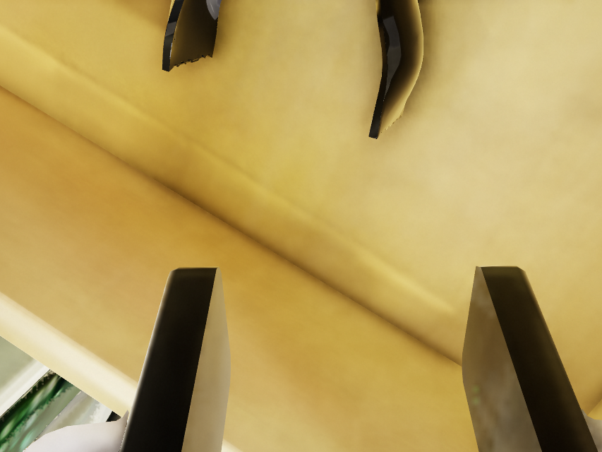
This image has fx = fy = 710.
Operator: Would the surface at x=501, y=176 be more than 14 inches from the camera in this shot?
A. Yes
B. No
Robot: B. No
Operator: So how far away from us is the surface at x=453, y=449 in this picture?
A. 4 inches
B. 8 inches
Robot: B. 8 inches
Operator: What's the depth of the surface at x=512, y=306 in this frame?
A. 4 inches
B. 2 inches
Robot: A. 4 inches
Operator: What depth would a depth sensor at the camera report for the surface at x=336, y=10?
A. 5 inches
B. 3 inches
C. 8 inches
Robot: C. 8 inches
Operator: what depth is the surface at x=98, y=441 at
A. 3 inches
B. 15 inches
C. 9 inches
D. 5 inches
Robot: A. 3 inches
